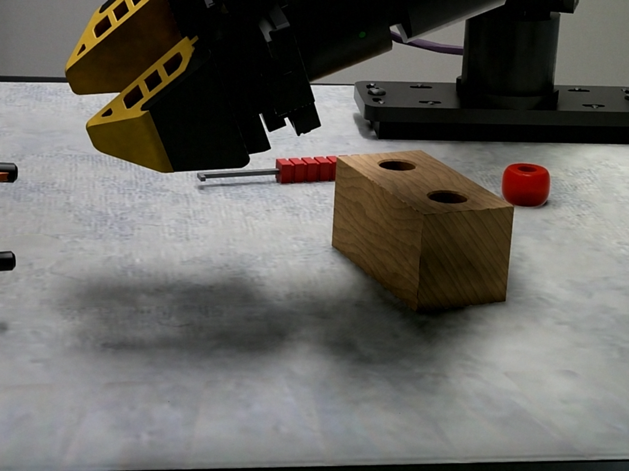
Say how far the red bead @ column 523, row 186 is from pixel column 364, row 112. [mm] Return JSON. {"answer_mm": 161}
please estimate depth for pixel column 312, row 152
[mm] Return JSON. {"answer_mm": 1078}
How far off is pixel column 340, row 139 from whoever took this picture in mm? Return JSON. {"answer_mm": 1112}
